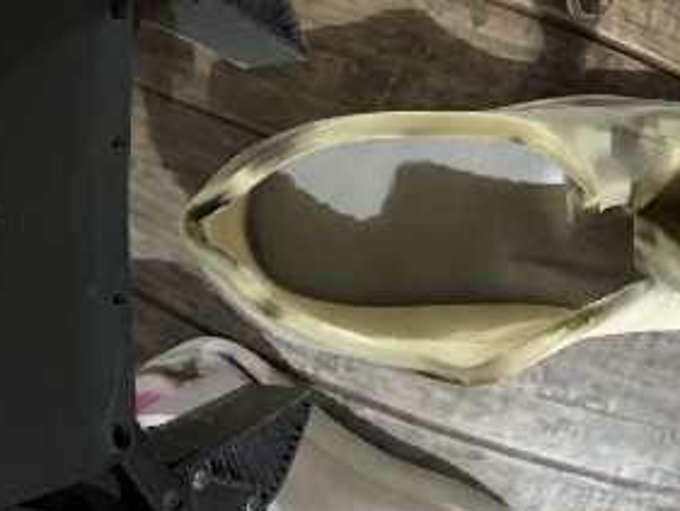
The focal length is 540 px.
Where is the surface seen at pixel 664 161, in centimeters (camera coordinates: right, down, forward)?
(11.2, -3.2, 16.3)

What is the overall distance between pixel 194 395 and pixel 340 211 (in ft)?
0.342

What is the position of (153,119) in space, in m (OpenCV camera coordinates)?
(-0.112, -0.073, 0.301)

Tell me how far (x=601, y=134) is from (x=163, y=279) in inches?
9.46

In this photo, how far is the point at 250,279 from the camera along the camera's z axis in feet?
0.542

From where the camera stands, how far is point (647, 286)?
0.538ft

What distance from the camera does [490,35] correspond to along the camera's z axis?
25.2 centimetres

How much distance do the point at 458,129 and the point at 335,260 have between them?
0.108 meters

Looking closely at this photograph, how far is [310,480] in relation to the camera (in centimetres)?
22.5

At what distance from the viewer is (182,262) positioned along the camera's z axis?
0.300 meters

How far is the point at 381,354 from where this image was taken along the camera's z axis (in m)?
0.177

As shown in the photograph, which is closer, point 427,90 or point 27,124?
point 27,124

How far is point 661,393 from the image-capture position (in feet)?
0.788

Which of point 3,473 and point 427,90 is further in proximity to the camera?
point 427,90

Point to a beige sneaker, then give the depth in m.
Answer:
(569, 204), 0.222 m

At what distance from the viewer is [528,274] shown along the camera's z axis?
0.739ft

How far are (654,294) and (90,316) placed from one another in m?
0.171
